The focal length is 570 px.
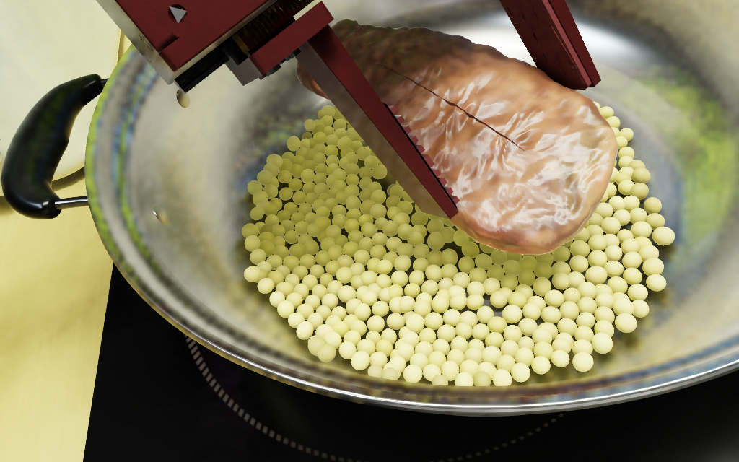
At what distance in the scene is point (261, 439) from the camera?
0.674ft

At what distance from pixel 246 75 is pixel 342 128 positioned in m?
0.13

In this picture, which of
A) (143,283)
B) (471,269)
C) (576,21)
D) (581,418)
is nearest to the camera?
(143,283)

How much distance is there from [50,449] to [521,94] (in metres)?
0.27

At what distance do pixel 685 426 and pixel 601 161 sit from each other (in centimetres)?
9.1

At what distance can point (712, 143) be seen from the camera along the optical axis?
9.55 inches

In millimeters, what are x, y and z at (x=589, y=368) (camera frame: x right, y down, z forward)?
(73, 46, 189)

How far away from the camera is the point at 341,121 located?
299 millimetres

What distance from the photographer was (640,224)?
227 mm

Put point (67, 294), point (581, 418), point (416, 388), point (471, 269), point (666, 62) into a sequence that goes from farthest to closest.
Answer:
1. point (67, 294)
2. point (666, 62)
3. point (471, 269)
4. point (581, 418)
5. point (416, 388)

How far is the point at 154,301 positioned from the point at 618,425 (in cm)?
15.0

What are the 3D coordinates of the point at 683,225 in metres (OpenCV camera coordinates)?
(0.125, -0.002, 0.228)

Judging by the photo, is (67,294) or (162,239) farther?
(67,294)

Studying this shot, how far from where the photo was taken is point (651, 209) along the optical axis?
0.23 meters

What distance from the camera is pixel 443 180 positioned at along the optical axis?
192mm

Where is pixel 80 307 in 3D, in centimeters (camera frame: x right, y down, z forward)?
(-16.6, 4.4, 32.8)

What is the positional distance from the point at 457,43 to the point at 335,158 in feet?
0.28

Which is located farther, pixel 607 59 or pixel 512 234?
pixel 607 59

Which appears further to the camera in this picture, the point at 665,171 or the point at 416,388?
the point at 665,171

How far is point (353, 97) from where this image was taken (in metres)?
0.17

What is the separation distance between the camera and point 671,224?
0.23 metres

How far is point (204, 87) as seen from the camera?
267mm
